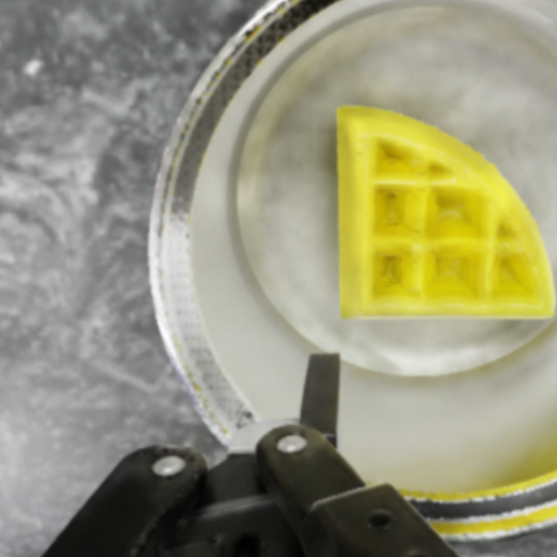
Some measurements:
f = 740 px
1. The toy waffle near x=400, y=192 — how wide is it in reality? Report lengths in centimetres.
Just about 6.9 centimetres.
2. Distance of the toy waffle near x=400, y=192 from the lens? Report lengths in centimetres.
Depth: 26.4 centimetres.
